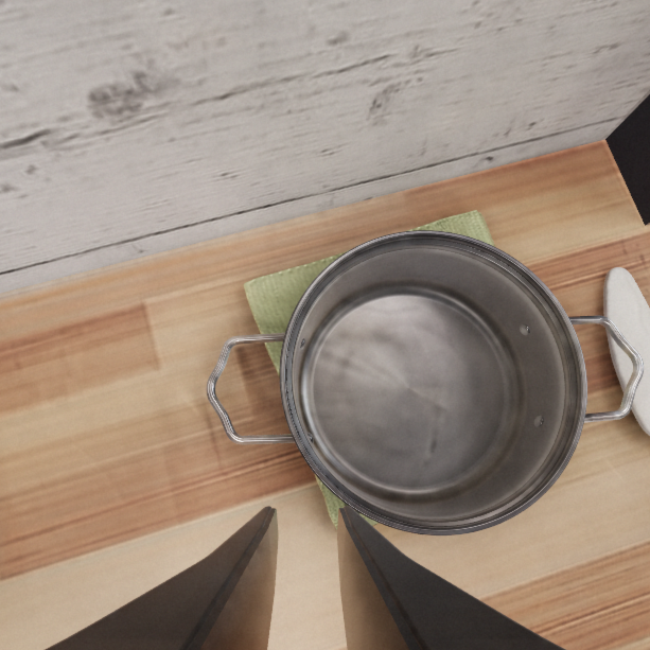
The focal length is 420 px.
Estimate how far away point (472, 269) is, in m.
0.150
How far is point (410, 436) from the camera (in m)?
0.158
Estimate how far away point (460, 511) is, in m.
0.134
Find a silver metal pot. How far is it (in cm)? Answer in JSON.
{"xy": [481, 369], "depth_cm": 16.4}
